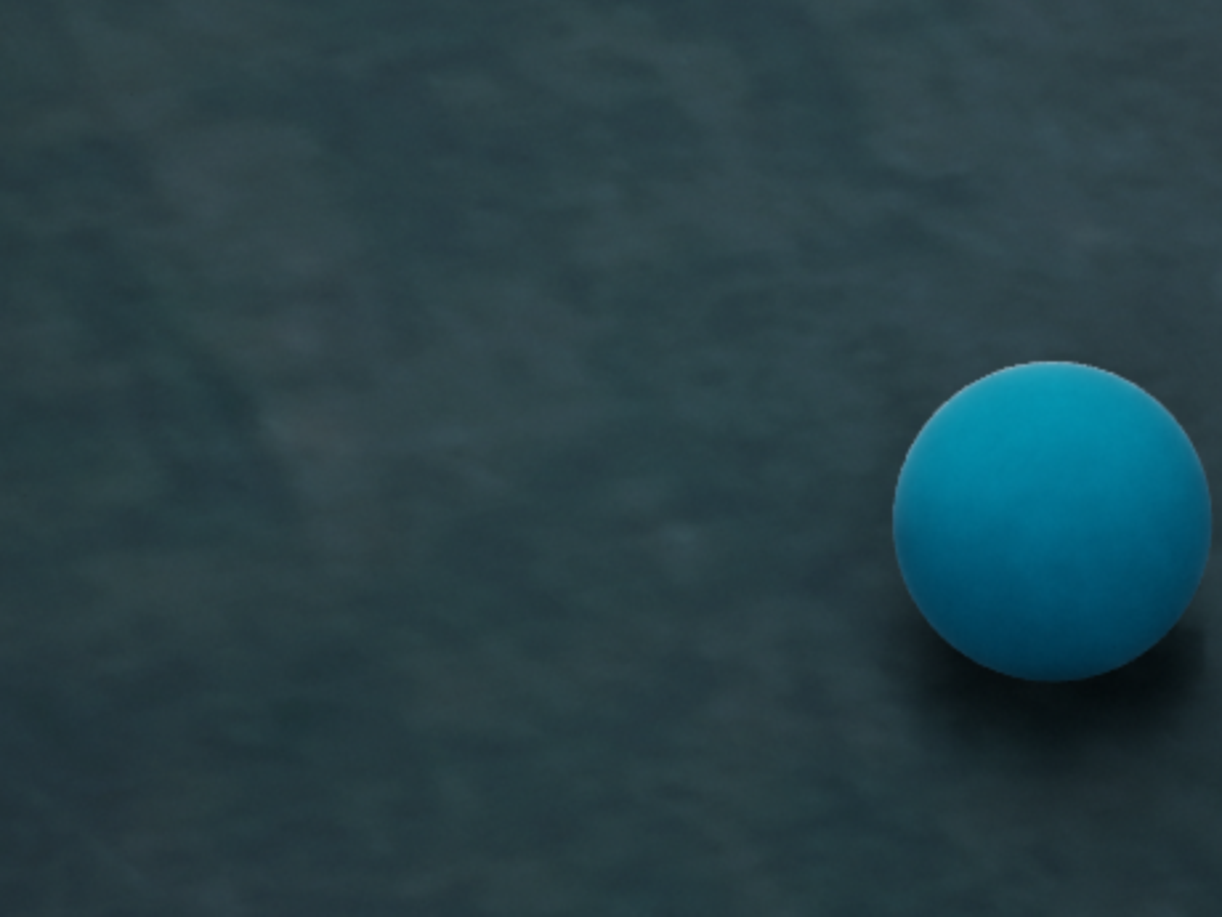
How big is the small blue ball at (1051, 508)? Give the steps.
Actual size ≈ 5.0 cm
Edges: (1051, 362), (1051, 680)
Size in the image = 680 − 362 = 318 px
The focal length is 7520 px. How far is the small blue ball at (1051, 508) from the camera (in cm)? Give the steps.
Distance from the camera = focal length × actual size ÷ size in the image = 7520 × 5.0 ÷ 318 = 118.2 cm
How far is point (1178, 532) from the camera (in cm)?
116.7
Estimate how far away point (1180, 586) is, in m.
1.171
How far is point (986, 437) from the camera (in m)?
1.165
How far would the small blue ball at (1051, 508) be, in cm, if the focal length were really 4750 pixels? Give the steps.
Distance from the camera = focal length × actual size ÷ size in the image = 4750 × 5.0 ÷ 318 = 74.7 cm
